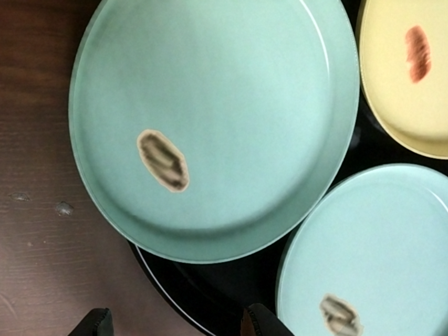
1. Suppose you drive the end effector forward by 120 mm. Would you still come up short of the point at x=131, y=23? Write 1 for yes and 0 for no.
1
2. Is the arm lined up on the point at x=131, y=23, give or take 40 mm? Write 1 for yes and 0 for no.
0
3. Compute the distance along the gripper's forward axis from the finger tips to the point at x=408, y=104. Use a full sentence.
Projected onto the approach axis, the distance from the fingertips to the point at x=408, y=104 comes to 217 mm.
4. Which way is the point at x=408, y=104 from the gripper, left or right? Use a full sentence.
From the hand's current position, the point at x=408, y=104 is to the right.
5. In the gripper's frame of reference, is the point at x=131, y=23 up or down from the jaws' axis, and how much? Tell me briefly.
It's 54 mm up.
